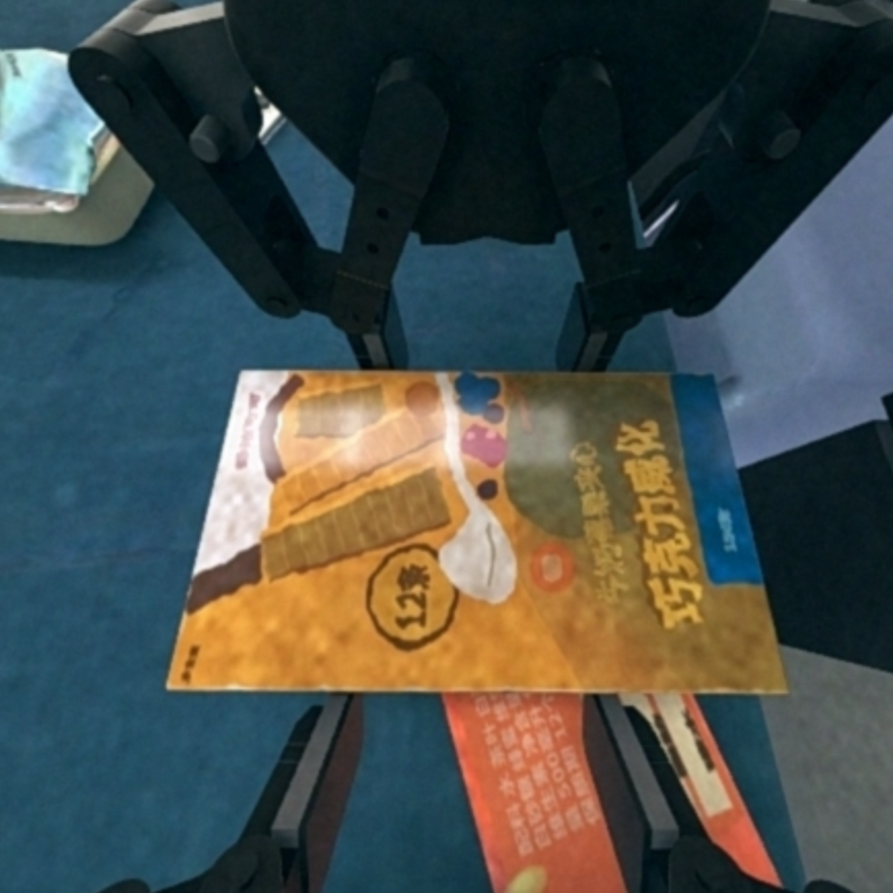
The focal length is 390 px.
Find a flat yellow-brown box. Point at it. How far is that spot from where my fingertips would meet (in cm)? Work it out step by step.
Where the fingertips would meet: pixel (473, 712), depth: about 11.1 cm
Flat yellow-brown box: pixel (612, 562), depth: about 10.6 cm
Forward = object depth - fingertip depth = 10.6 - 11.1 = -0.5 cm
Right of the fingertips: about 3.7 cm
Down from the fingertips: about -4.4 cm
Total distance = sqrt(forward^2 + right^2 + down^2) = sqrt((-0.5)^2 + 3.7^2 + (-4.4)^2) = 5.8 cm
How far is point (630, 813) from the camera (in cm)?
8.0
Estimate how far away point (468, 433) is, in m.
0.118
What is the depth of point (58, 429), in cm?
24.1
